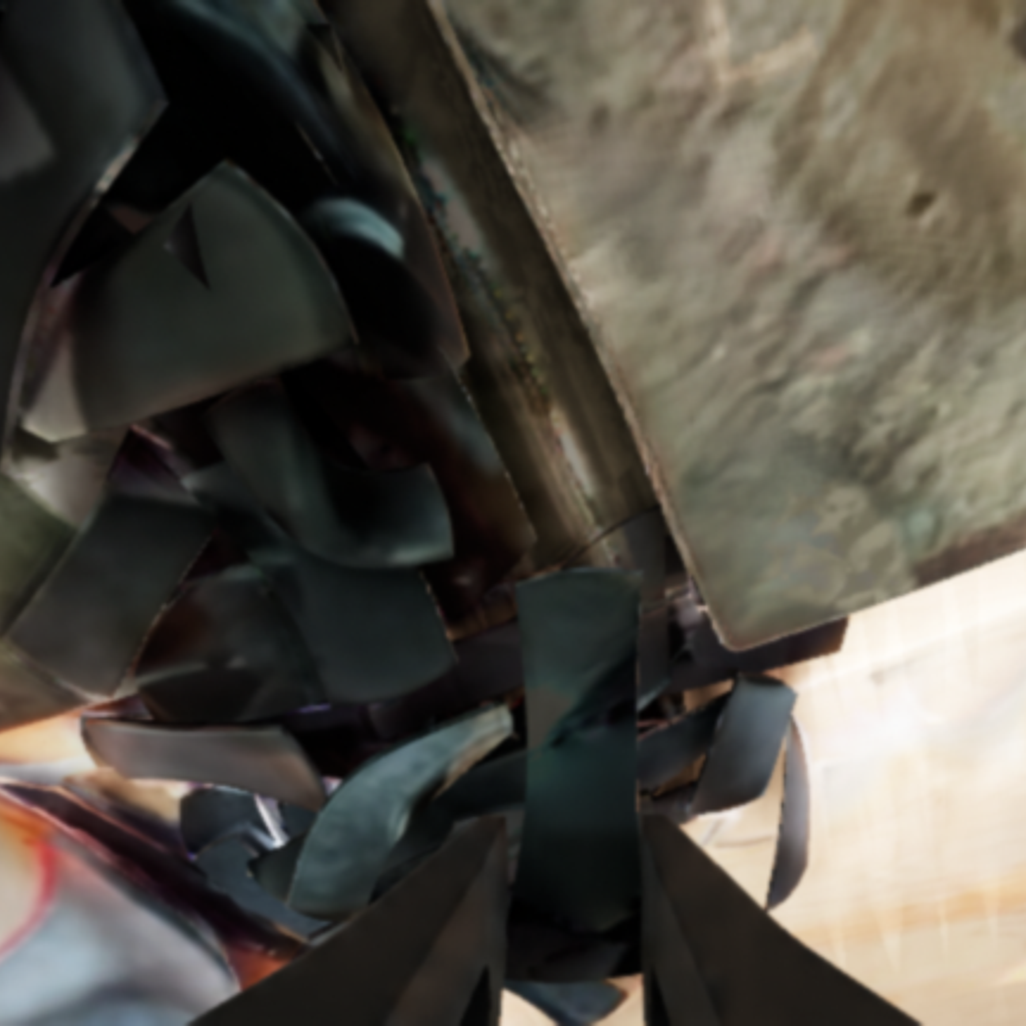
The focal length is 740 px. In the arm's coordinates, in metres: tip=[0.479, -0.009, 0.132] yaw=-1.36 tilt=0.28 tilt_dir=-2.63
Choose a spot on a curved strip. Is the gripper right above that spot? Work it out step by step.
Curved strip: pixel (343, 834)
Spot straight below the gripper: (556, 614)
Error right in the picture ≈ -0.038 m
Error up in the picture ≈ -0.033 m
Picture right, in the arm's axes = (cos(yaw), sin(yaw)) = (cos(-1.36), sin(-1.36)) = (0.209, -0.978)
Picture up, in the arm's axes = (-sin(yaw), cos(yaw)) = (0.978, 0.209)
Move = error right * picture right + error up * picture up = -0.038 * (0.209, -0.978) + (-0.033) * (0.978, 0.209) = (-0.040, 0.030) m
Target = tip + move = (0.479, -0.009) + (-0.040, 0.030) = (0.439, 0.021) m
Distance to move = sqrt((-0.040)^2 + 0.030^2) = 0.050 m
Lined up (within 0.02 m)? 0.050 >= 0.02, so no
